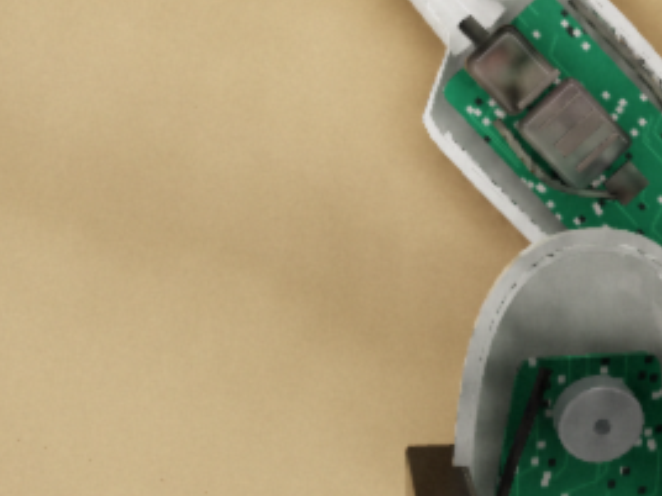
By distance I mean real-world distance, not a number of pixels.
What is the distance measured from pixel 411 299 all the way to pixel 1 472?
0.086 m

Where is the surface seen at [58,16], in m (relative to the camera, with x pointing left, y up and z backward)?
(0.050, 0.042, -0.204)

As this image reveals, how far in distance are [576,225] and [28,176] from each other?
10.0 centimetres

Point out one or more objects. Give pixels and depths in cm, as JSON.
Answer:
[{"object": "electronic assembly", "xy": [613, 154], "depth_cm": 19.1}]

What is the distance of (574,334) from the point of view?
0.531ft

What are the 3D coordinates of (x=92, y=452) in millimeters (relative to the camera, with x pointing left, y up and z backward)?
(46, -39, -219)

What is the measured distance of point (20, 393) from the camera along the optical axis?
0.217 m

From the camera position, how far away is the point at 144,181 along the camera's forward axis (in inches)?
8.25

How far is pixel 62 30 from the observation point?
20.5 cm

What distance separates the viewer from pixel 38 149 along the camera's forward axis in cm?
20.9

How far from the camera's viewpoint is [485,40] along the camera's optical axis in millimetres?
188

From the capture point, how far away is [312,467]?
21.9cm

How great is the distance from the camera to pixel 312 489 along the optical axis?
220mm

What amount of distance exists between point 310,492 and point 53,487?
1.95 inches
